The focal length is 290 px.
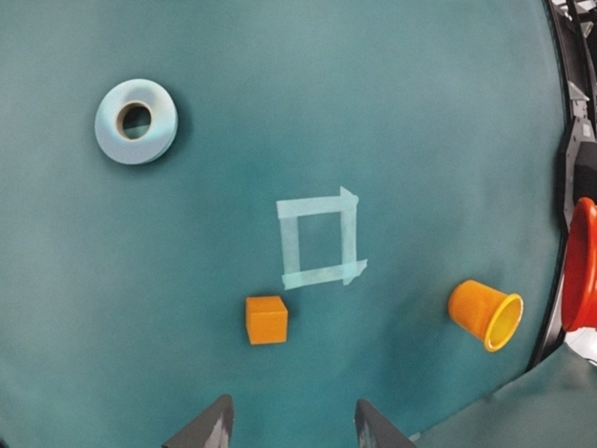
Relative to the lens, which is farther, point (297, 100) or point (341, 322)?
point (341, 322)

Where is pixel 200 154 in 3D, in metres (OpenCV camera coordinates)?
(-0.063, -0.044, 0.177)

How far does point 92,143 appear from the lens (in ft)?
0.50

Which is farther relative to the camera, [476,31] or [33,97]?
[476,31]

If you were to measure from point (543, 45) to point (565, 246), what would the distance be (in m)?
0.31

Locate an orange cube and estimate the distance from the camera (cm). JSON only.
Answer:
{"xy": [269, 314], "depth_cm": 18.5}

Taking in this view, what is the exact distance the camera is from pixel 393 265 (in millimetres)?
239

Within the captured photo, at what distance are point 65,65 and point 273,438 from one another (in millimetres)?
372

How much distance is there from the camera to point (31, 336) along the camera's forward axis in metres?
0.16

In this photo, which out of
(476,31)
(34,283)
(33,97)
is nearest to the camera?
(33,97)

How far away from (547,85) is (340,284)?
40.7 cm

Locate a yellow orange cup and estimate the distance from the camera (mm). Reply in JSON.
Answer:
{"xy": [480, 319], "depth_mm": 223}

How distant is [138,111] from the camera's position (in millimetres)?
159

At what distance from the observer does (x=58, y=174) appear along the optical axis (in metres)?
0.15

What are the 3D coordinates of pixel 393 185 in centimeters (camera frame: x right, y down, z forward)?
(7.6, -3.0, 22.3)

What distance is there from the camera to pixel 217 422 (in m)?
0.08

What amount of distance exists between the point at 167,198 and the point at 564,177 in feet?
1.55

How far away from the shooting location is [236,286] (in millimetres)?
202

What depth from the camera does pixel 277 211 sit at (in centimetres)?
20.0
